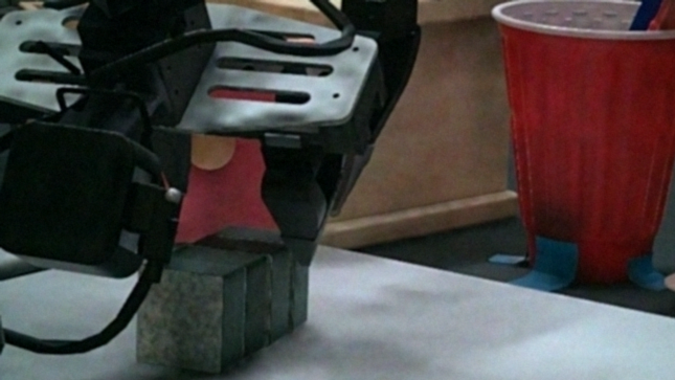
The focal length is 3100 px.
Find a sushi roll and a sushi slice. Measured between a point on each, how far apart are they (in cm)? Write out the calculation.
Sushi roll: pixel (172, 326), depth ~ 118.4 cm
Sushi slice: pixel (272, 251), depth ~ 121.7 cm
Gap across the image ~ 4.6 cm
Depth gap = 121.7 - 118.4 = 3.3 cm
Straight-line distance = sqrt(gap across the image**2 + depth gap**2) = sqrt(4.6**2 + 3.3**2) = 5.7 cm
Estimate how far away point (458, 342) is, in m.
1.243
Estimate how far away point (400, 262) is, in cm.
137.7
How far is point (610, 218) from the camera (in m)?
1.373
